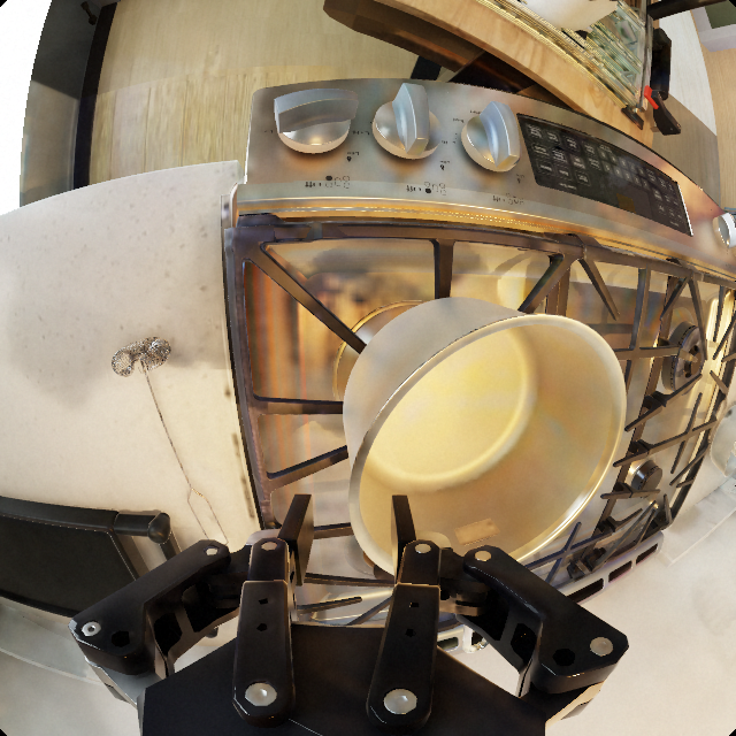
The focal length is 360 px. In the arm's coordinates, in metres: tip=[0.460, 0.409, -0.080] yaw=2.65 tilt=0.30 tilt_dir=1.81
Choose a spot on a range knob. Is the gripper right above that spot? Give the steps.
Range knob: at (312, 131)
Spot straight below the gripper: (350, 507)
Gap right in the image: about -0.004 m
Gap up in the image: about 0.187 m
Image right, in the arm's axes = (cos(yaw), sin(yaw)) = (cos(2.65), sin(2.65)) = (-0.882, 0.472)
Image up, in the arm's axes = (-sin(yaw), cos(yaw)) = (-0.472, -0.882)
Move = gap right * image right + gap up * image up = -0.004 * (-0.882, 0.472) + 0.187 * (-0.472, -0.882) = (-0.085, -0.167) m
New position = tip + move = (0.460, 0.409) + (-0.085, -0.167) = (0.375, 0.242) m
Distance to move = sqrt((-0.085)^2 + (-0.167)^2) = 0.187 m
Lined up (within 0.02 m)? 0.187 >= 0.02, so no
